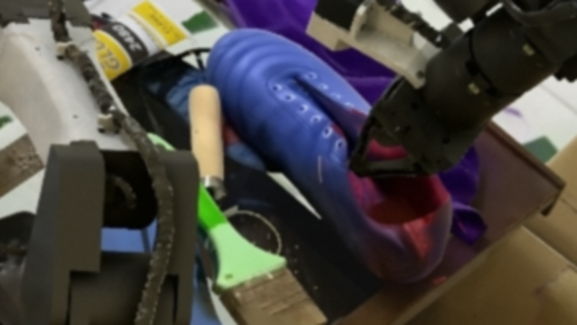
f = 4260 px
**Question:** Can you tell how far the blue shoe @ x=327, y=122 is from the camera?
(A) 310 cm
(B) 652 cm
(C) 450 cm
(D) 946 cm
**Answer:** A

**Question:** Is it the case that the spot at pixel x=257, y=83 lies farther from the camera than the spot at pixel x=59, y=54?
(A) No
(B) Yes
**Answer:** B

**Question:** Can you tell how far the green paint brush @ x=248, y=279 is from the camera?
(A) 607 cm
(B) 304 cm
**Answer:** B

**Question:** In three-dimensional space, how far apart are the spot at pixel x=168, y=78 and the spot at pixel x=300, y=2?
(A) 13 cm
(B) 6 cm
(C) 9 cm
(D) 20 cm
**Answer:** A

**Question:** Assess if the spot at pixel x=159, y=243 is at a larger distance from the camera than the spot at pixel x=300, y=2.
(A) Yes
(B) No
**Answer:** B

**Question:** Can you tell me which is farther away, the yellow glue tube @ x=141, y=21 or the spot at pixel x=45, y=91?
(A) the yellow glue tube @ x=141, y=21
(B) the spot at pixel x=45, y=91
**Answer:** A

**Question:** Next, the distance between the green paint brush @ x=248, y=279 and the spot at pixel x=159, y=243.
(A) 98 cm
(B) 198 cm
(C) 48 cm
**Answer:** C

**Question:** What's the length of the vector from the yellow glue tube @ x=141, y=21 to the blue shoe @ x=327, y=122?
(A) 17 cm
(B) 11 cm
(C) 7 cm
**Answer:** A

